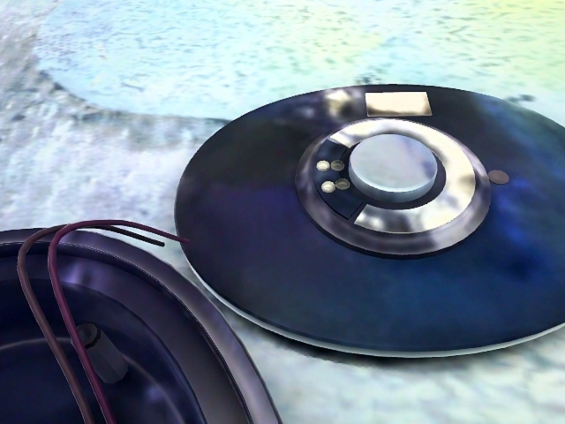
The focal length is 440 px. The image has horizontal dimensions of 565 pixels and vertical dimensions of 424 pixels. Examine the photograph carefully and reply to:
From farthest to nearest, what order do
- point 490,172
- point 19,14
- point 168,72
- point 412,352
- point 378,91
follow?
point 19,14 → point 168,72 → point 378,91 → point 490,172 → point 412,352

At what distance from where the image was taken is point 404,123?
110mm

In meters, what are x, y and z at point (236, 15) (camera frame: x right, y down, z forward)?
(-0.018, -0.077, 0.173)

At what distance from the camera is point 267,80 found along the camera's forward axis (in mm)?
143

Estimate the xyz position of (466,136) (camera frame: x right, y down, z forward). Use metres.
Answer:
(0.045, -0.018, 0.111)

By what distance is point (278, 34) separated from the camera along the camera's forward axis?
6.35 inches

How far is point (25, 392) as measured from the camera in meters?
0.073

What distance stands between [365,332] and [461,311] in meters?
0.018

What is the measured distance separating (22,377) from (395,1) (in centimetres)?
17.1

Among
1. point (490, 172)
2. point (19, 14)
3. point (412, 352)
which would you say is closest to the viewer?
point (412, 352)

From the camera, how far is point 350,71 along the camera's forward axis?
0.144 m

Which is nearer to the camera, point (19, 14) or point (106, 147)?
point (106, 147)

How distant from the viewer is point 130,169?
11.9 cm

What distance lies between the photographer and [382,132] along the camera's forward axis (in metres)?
0.108

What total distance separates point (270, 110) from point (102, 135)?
51mm

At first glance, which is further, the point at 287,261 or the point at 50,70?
the point at 50,70

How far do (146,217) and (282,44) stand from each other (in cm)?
8.5

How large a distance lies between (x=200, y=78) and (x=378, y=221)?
86mm

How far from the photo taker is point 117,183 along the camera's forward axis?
11.6cm

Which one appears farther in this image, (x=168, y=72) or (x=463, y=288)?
(x=168, y=72)

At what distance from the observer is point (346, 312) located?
0.269ft

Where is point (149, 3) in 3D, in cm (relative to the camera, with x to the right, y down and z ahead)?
(-5.6, -8.8, 18.4)

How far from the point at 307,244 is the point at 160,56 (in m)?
0.102
